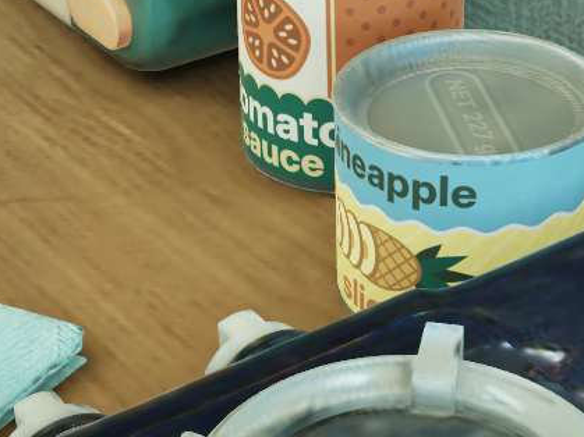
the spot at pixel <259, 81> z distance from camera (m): 0.443
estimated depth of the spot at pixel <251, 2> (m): 0.433
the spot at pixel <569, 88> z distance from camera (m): 0.394
